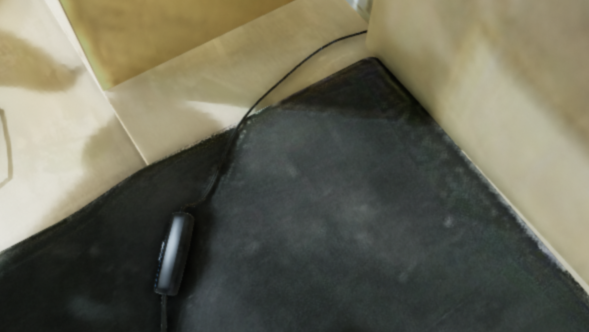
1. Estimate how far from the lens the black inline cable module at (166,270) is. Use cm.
42.9 centimeters
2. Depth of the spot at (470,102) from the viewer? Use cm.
44.7 centimeters
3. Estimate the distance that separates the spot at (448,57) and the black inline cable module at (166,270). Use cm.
27.7 centimeters
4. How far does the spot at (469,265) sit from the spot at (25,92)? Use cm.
43.0 centimeters
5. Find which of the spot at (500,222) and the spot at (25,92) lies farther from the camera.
The spot at (25,92)
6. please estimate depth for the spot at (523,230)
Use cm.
45.8 centimeters
